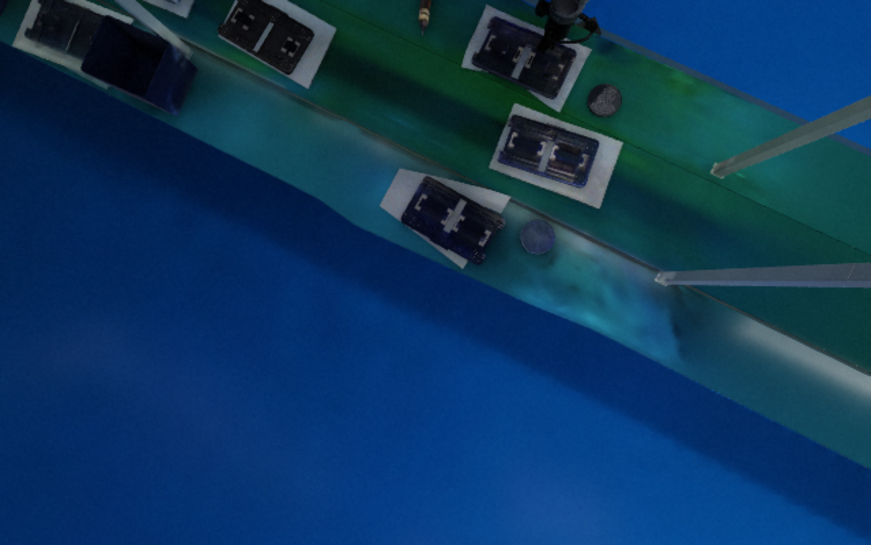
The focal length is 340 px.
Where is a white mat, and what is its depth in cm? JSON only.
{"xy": [403, 177], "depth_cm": 107.3}
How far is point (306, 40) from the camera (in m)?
1.096
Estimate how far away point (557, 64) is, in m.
1.049
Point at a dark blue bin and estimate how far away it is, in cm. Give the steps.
Location: (113, 61)
Edges: (128, 93), (154, 35)
Size in pixels = √((154 - 128)² + (93 - 35)²) = 64 px
Physical size ≈ 19.3 cm
Distance = focal length × physical size / size in pixels = 340 × 19.3 / 64 = 102.5 cm
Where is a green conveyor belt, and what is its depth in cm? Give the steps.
Location: (388, 71)
Edges: (479, 183), (520, 94)
Size in pixels = √((520 - 479)² + (183 - 94)²) = 98 px
Physical size ≈ 30.6 cm
Distance = focal length × physical size / size in pixels = 340 × 30.6 / 98 = 106.2 cm
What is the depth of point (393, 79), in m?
1.090
